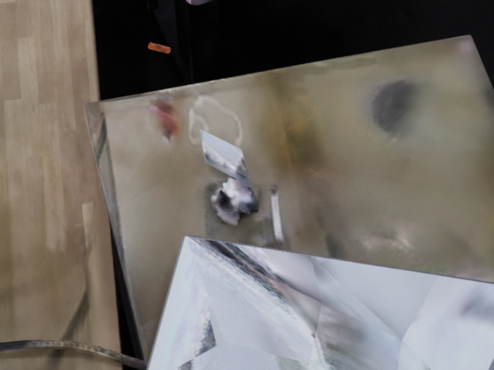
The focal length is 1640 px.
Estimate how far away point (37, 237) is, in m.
2.452
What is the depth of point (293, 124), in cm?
244.6
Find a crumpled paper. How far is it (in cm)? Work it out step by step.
Pixel: (224, 202)
Endpoints: (223, 189), (250, 213)
Size in pixels = sqrt((250 - 223)**2 + (213 - 189)**2) = 36 px
Actual size ~ 5.3 cm
Distance = focal length * actual size / size in pixels = 1640 * 5.3 / 36 = 241.4 cm
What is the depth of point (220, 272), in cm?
210.0
